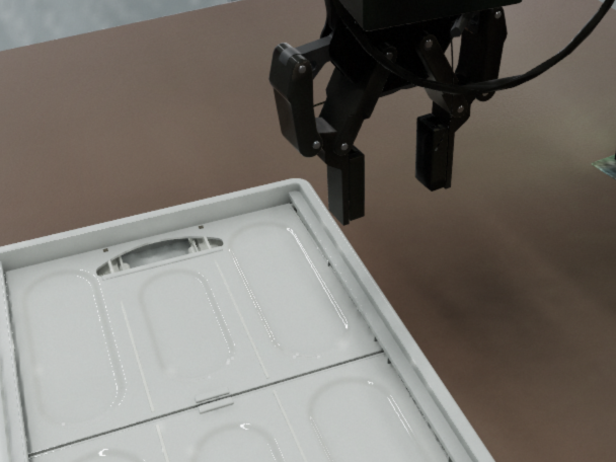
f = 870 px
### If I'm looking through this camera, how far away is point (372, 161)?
approx. 879 mm

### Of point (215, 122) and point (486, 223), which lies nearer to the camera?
point (486, 223)

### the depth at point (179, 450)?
approx. 554 mm

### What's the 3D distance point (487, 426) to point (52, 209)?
approx. 467 mm

